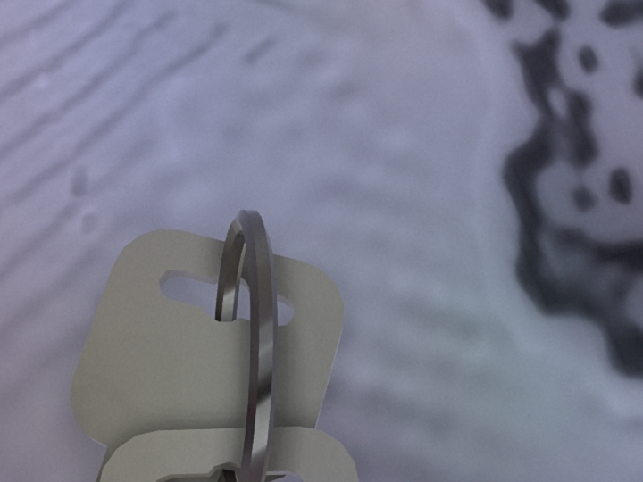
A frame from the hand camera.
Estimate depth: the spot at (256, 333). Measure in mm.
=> 75 millimeters.
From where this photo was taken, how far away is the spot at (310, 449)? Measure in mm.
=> 90 millimeters.
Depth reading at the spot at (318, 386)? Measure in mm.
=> 94 millimeters.
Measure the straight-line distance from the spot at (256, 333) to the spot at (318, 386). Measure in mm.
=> 20 millimeters.
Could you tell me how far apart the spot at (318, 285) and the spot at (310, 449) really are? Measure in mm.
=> 16 millimeters.
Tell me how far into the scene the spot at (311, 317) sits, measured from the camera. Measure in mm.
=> 96 millimeters.
